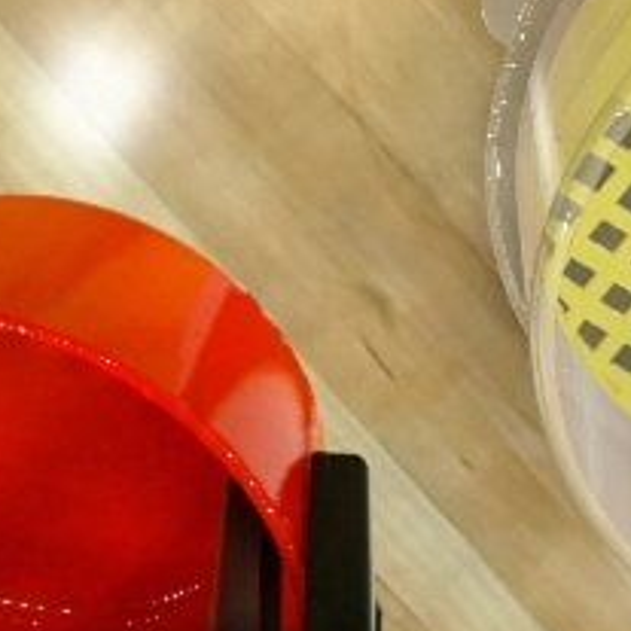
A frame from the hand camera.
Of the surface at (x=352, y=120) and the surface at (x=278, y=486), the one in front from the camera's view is the surface at (x=278, y=486).
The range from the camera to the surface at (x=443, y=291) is 11.5 in.
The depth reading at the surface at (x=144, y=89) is 10.9 in.
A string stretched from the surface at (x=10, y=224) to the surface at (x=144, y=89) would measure 5.8 in.
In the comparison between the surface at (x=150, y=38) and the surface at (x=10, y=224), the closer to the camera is the surface at (x=10, y=224).
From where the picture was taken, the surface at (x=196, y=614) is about 6.8 in away.
